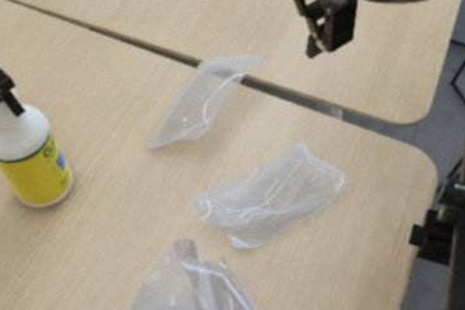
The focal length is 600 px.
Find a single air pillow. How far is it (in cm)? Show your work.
Location: (202, 110)
Edges: (159, 146), (240, 55)
Apparent span = sqrt((240 - 159)^2 + (146 - 55)^2) = 122 px
Physical span: about 16.2 cm
Distance from the camera = focal length * physical span / apparent span = 600 * 16.2 / 122 = 79.7 cm
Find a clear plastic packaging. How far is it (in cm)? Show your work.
Location: (251, 201)
Edges: (213, 227), (331, 167)
Apparent span = sqrt((331 - 213)^2 + (227 - 167)^2) = 132 px
Physical span: about 16.5 cm
Distance from the camera = focal length * physical span / apparent span = 600 * 16.5 / 132 = 75.0 cm
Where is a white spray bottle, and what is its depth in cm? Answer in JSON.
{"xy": [23, 161], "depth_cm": 64.5}
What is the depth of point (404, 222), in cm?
76.2
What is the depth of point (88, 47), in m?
0.881
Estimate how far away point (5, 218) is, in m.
0.718
